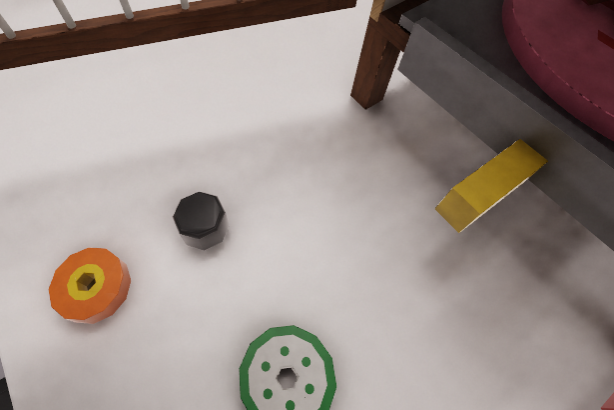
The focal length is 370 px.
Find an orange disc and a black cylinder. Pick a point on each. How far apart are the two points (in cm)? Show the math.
Orange disc: at (85, 309), depth ≈ 15.0 cm
Black cylinder: at (198, 219), depth ≈ 16.1 cm
Difference across the image ≈ 5.6 cm
Depth difference = 16.1 - 15.0 = 1.1 cm
Distance = √(difference across the image² + depth difference²) = √(5.6² + 1.1²) = 5.7 cm
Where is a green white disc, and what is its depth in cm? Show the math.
Location: (279, 352)
Edges: (239, 387), (335, 375)
Size in pixels = √((335 - 239)² + (387 - 375)²) = 97 px
Physical size ≈ 3.6 cm
Distance = focal length × physical size / size in pixels = 370 × 3.6 / 97 = 13.7 cm
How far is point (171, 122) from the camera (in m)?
0.212
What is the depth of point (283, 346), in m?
0.143
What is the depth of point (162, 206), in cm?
18.5
